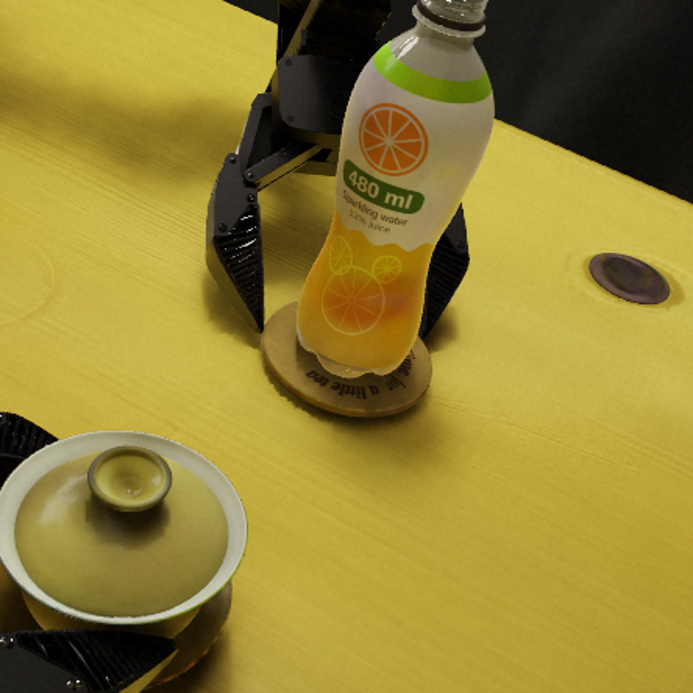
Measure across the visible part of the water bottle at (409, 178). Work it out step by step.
True span ≈ 6.1 cm
Edges: (338, 154), (463, 196)
Span in pixels = √((463 − 338)² + (196 − 154)²) = 132 px
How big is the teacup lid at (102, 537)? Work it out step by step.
True span ≈ 7.5 cm
Edges: (18, 557), (222, 510)
Span in pixels = √((222 − 18)² + (557 − 510)²) = 209 px
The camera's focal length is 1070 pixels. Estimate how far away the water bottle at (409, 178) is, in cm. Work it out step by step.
Distance = focal length × true span ÷ span in pixels = 1070 × 6.1 ÷ 132 = 49.4 cm
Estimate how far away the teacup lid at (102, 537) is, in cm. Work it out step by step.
Distance = focal length × true span ÷ span in pixels = 1070 × 7.5 ÷ 209 = 38.4 cm
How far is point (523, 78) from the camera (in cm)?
119.1
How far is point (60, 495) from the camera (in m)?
0.387
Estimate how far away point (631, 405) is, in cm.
61.6
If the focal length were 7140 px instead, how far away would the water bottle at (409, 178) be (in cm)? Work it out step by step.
Distance = focal length × true span ÷ span in pixels = 7140 × 6.1 ÷ 132 = 330.0 cm
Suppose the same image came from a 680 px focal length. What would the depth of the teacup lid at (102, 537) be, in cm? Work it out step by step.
Distance = focal length × true span ÷ span in pixels = 680 × 7.5 ÷ 209 = 24.4 cm
